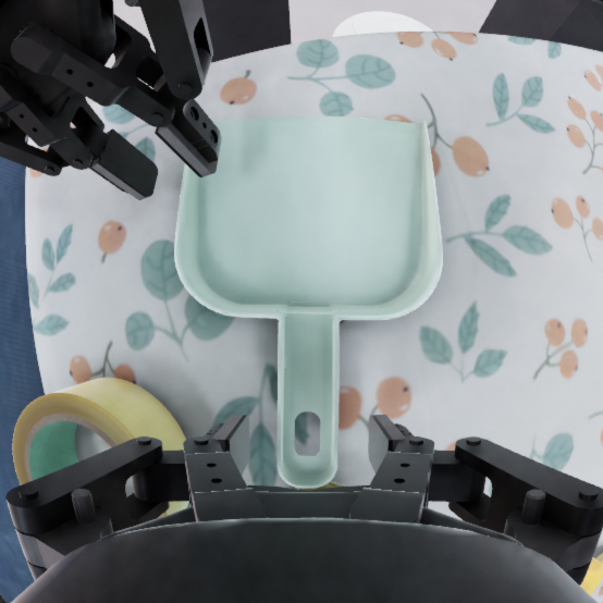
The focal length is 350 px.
[INFO] estimated depth of the green dustpan at [314, 229]: 19 centimeters.
[INFO] camera-to-pixel [266, 275] distance: 19 centimeters.
[INFO] pixel [161, 546] distance from lens: 2 centimeters.
[INFO] relative depth pixel [448, 209] wrt pixel [431, 494]: 9 centimeters.
[INFO] farther item, pixel [13, 229] vs pixel [393, 435]: Pixel [13, 229].
[INFO] est. distance the green dustpan at [314, 229] to pixel [13, 229]: 22 centimeters.
[INFO] distance camera to pixel [182, 133]: 13 centimeters.
[INFO] pixel [161, 546] → pixel [182, 133] length: 14 centimeters.
